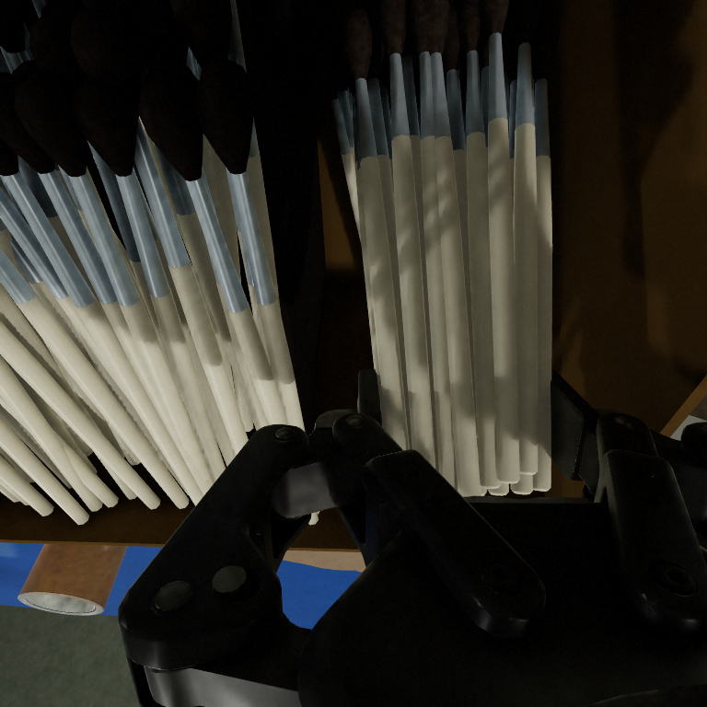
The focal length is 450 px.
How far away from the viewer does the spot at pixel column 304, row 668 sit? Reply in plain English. The spot at pixel column 304, row 668 sits 6.3 cm from the camera.
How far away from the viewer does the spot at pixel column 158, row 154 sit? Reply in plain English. The spot at pixel column 158, row 154 sits 11.6 cm from the camera.
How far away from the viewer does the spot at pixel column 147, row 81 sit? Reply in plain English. The spot at pixel column 147, row 81 sits 9.8 cm from the camera.
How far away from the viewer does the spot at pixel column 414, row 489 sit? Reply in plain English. The spot at pixel column 414, row 489 sits 8.5 cm from the camera.
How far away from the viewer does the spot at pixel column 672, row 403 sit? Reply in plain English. The spot at pixel column 672, row 403 sits 13.6 cm from the camera.
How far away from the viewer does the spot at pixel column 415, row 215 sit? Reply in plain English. The spot at pixel column 415, row 215 sits 14.3 cm from the camera.
